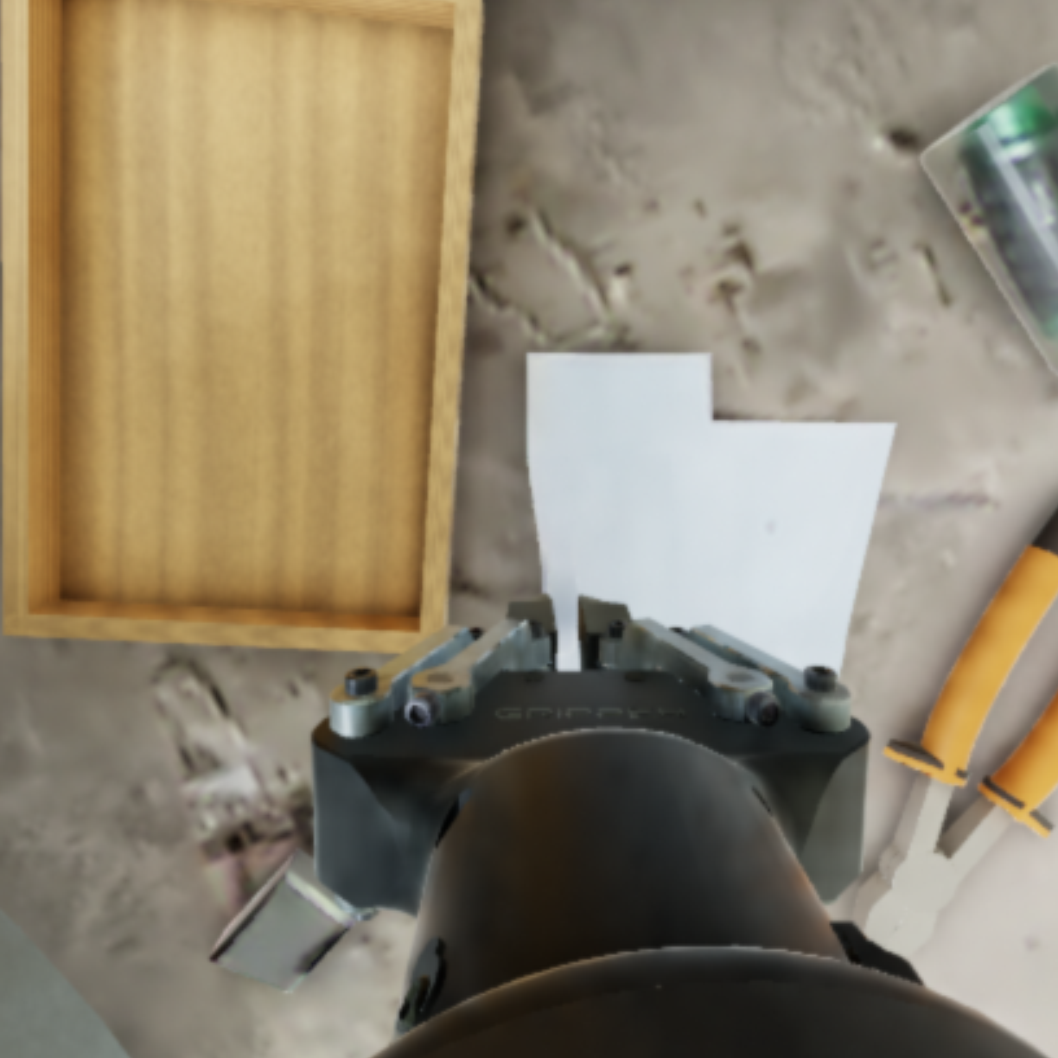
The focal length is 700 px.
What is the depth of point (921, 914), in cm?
28.4
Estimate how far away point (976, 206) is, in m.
0.252
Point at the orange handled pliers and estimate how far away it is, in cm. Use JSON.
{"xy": [1041, 571], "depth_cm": 27.0}
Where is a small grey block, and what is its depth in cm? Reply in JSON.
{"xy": [294, 921], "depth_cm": 27.2}
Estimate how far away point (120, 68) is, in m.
0.243
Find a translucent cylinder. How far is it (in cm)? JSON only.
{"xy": [1030, 232], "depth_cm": 24.5}
